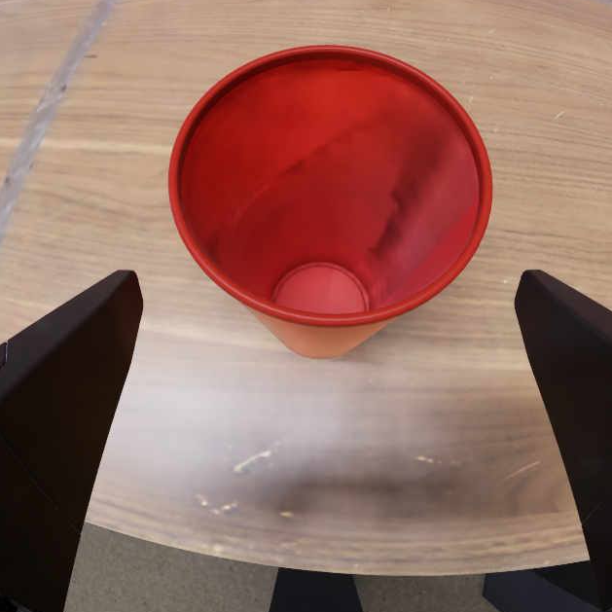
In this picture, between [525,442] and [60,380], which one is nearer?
[60,380]

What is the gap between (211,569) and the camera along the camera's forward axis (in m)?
0.96

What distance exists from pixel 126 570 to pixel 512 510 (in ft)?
3.59

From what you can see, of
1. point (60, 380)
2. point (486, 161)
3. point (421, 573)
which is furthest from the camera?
point (421, 573)

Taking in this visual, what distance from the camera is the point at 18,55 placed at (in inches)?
11.07

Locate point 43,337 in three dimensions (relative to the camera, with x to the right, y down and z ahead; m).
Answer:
(-0.044, 0.007, 0.067)

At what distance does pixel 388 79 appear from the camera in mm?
110

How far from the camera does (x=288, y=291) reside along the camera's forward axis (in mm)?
227

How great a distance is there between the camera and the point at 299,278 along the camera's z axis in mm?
228

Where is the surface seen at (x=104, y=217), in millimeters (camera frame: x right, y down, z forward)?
(-118, -49, 241)

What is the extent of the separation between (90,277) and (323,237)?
13.3 centimetres

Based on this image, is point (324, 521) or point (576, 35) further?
point (576, 35)

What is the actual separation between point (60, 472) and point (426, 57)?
313mm

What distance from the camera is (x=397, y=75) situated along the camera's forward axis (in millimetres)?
107

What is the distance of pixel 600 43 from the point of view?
281mm

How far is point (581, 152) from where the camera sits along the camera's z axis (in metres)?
0.25

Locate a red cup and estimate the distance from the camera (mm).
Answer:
(372, 217), 175 mm

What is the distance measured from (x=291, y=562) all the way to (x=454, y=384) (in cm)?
11.9
